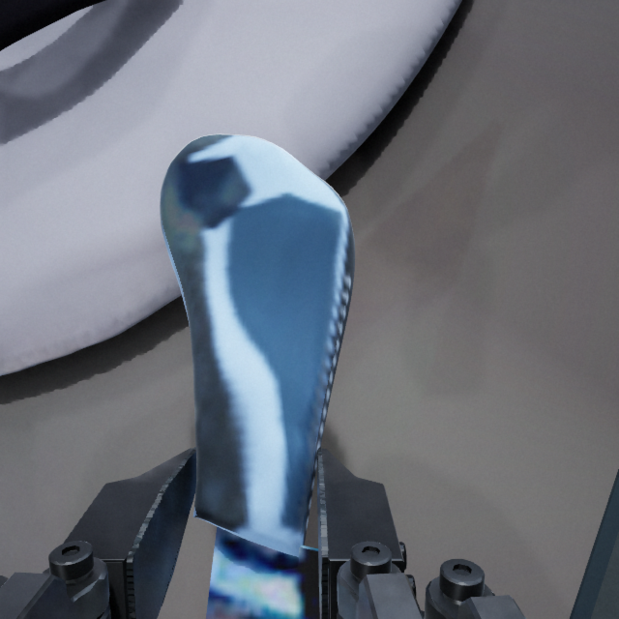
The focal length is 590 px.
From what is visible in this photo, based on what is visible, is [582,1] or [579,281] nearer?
[579,281]

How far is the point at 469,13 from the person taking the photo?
26.1cm

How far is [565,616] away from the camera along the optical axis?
0.657ft

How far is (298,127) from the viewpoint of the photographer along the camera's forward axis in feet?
0.744

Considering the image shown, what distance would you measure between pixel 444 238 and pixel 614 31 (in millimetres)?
122

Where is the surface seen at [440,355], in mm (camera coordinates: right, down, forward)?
(49, 17, 224)

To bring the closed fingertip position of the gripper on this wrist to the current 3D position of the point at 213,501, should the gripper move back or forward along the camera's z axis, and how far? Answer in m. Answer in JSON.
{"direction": "back", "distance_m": 0.022}

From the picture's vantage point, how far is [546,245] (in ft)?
0.765

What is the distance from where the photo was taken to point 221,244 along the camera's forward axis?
0.158 m

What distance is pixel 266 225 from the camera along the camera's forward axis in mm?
155

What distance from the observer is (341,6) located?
0.789 feet

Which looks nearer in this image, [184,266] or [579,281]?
[184,266]

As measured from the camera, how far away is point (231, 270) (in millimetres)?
156

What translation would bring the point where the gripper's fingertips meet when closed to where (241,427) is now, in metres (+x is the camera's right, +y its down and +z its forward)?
(-0.003, -0.011, -0.019)

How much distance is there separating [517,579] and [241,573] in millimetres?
113

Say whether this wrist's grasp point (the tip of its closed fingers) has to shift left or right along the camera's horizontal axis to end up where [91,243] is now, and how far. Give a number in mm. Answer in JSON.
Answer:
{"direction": "left", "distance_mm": 66}

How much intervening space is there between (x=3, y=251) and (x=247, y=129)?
0.100 m

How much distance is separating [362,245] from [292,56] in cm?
7.9

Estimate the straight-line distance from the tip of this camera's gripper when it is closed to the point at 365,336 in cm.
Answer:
8.3

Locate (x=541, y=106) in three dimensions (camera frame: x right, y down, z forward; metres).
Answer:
(0.097, -0.085, 0.248)

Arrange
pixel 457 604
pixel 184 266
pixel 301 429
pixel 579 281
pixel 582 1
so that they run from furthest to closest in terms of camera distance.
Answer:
1. pixel 582 1
2. pixel 579 281
3. pixel 184 266
4. pixel 301 429
5. pixel 457 604

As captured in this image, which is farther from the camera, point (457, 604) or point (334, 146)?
point (334, 146)

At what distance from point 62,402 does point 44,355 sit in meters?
0.020

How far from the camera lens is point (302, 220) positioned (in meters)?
0.154

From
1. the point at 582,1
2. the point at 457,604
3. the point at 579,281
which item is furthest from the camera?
the point at 582,1

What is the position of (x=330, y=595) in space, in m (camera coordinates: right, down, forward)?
(0.003, 0.046, 0.096)

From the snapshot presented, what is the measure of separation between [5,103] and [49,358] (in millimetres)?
102
